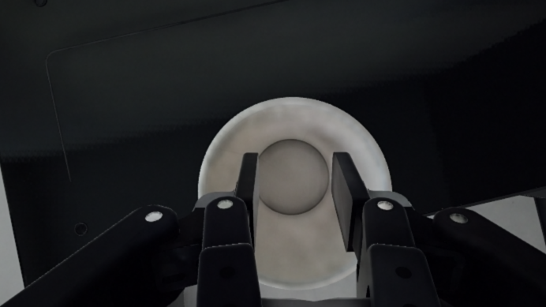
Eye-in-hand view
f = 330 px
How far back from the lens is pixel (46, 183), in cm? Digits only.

28

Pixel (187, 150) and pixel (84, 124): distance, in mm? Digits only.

89

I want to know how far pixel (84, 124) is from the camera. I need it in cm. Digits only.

28

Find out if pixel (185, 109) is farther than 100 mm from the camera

yep

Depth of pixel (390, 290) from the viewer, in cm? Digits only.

6

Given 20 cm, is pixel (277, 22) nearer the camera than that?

nope

